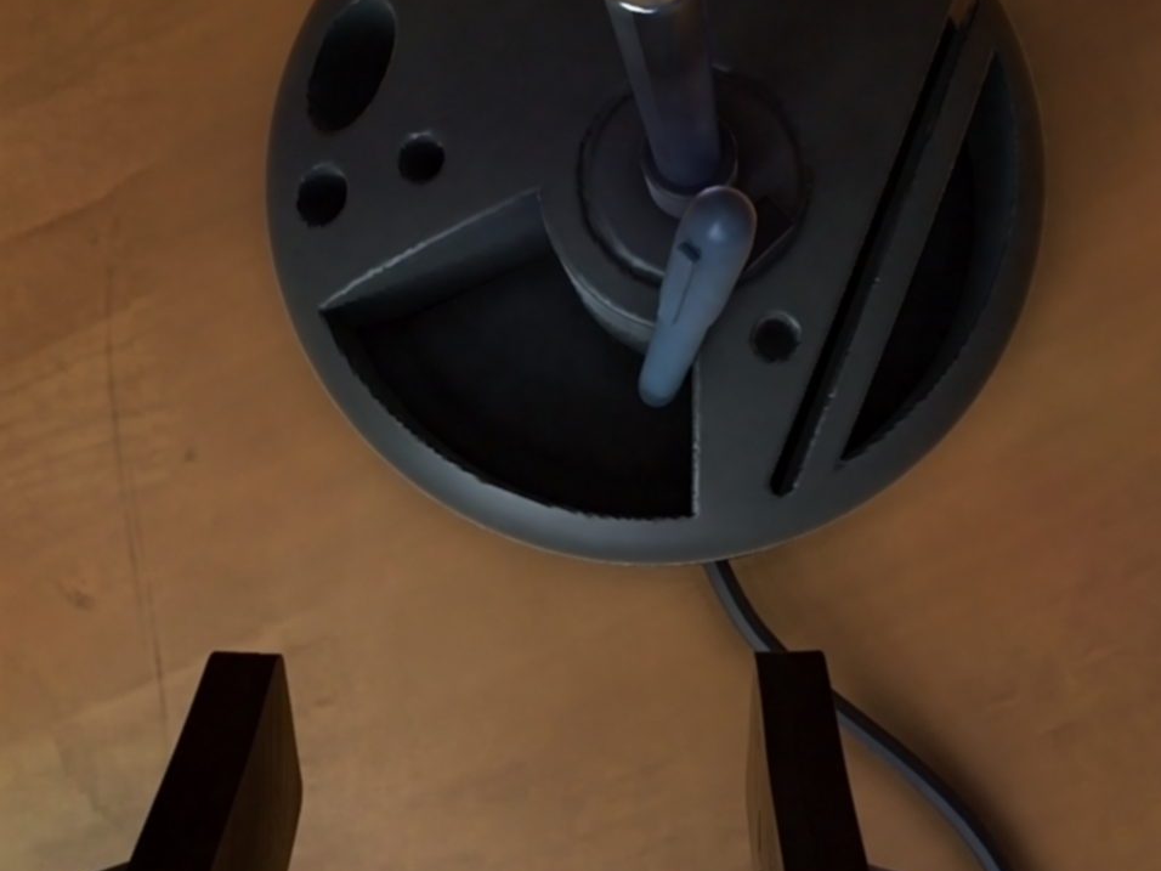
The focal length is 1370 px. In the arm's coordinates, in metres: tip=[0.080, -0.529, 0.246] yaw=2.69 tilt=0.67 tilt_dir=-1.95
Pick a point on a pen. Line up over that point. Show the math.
Pen: pixel (701, 271)
Going straight down, the gripper lands at: (623, 604)
Error right in the image ≈ 0.019 m
Error up in the image ≈ 0.051 m
Image right, in the arm's axes = (cos(yaw), sin(yaw)) = (cos(2.69), sin(2.69)) = (-0.900, 0.436)
Image up, in the arm's axes = (-sin(yaw), cos(yaw)) = (-0.436, -0.900)
Move = error right * image right + error up * image up = 0.019 * (-0.900, 0.436) + 0.051 * (-0.436, -0.900) = (-0.039, -0.038) m
New position = tip + move = (0.080, -0.529) + (-0.039, -0.038) = (0.041, -0.567) m
Distance to move = sqrt((-0.039)^2 + (-0.038)^2) = 0.054 m
Lined up before moving (within 0.02 m)? 0.054 >= 0.02, so no
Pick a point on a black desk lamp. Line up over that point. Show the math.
Black desk lamp: pixel (539, 69)
Going straight down, the gripper lands at: (623, 604)
Error right in the image ≈ -0.012 m
Error up in the image ≈ 0.105 m
Image right, in the arm's axes = (cos(yaw), sin(yaw)) = (cos(2.69), sin(2.69)) = (-0.900, 0.436)
Image up, in the arm's axes = (-sin(yaw), cos(yaw)) = (-0.436, -0.900)
Move = error right * image right + error up * image up = -0.012 * (-0.900, 0.436) + 0.105 * (-0.436, -0.900) = (-0.035, -0.100) m
New position = tip + move = (0.080, -0.529) + (-0.035, -0.100) = (0.045, -0.629) m
Distance to move = sqrt((-0.035)^2 + (-0.100)^2) = 0.106 m
Lined up before moving (within 0.02 m)? 0.106 >= 0.02, so no
